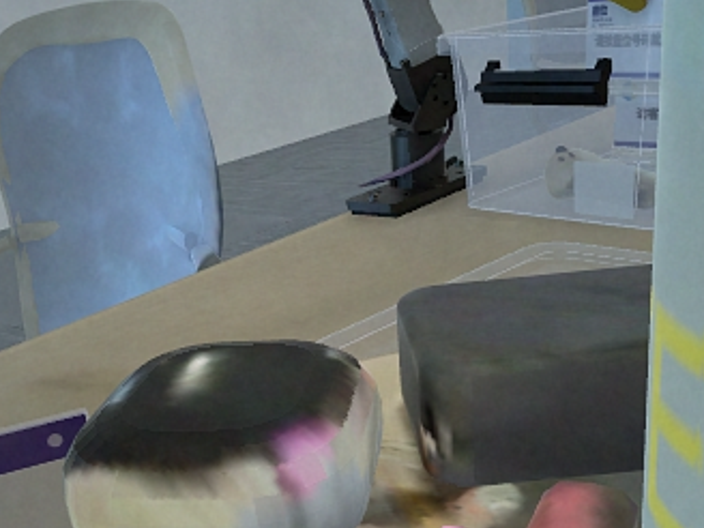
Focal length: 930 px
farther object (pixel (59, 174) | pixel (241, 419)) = pixel (59, 174)
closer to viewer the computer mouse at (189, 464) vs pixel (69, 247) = the computer mouse at (189, 464)
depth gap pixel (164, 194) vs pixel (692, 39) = 52.2 in
